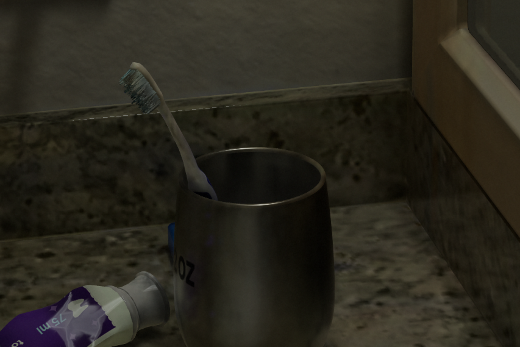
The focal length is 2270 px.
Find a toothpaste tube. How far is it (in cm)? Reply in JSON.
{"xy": [45, 333], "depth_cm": 122.8}
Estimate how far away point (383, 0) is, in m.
1.406
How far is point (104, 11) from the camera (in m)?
1.366
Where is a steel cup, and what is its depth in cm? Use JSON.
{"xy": [228, 258], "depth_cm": 117.9}
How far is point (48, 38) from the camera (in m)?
1.365
